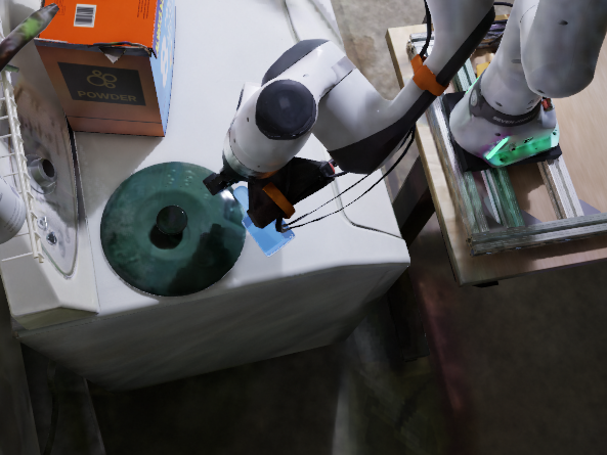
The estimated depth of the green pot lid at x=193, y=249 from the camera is 3.6ft.
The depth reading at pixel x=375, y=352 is 6.7ft.
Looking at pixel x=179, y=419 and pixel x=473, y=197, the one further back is pixel x=179, y=419.
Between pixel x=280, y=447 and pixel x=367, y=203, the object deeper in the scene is pixel x=280, y=447.
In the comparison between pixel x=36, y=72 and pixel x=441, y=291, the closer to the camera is pixel x=36, y=72.
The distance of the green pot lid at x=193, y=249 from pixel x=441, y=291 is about 4.0ft.
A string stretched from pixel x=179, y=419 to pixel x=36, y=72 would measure 3.8ft.
